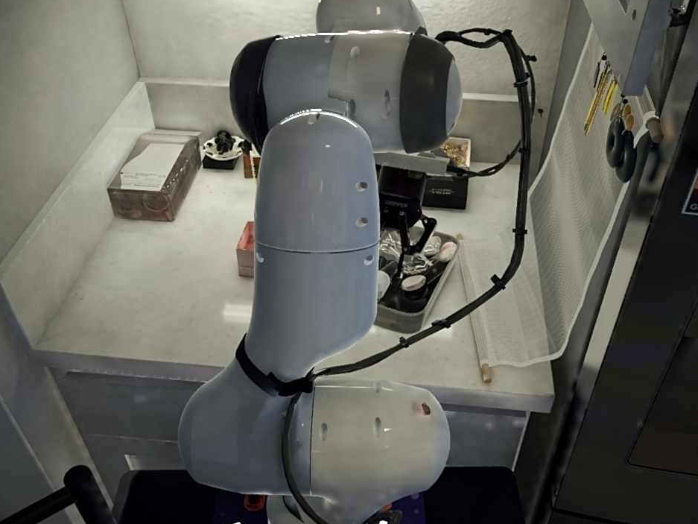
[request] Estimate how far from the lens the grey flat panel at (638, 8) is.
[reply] About 613 mm
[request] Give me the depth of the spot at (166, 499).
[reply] About 1004 mm
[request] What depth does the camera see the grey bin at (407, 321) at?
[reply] About 1097 mm
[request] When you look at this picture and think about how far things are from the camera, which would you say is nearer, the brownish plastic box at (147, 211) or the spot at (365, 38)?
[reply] The spot at (365, 38)
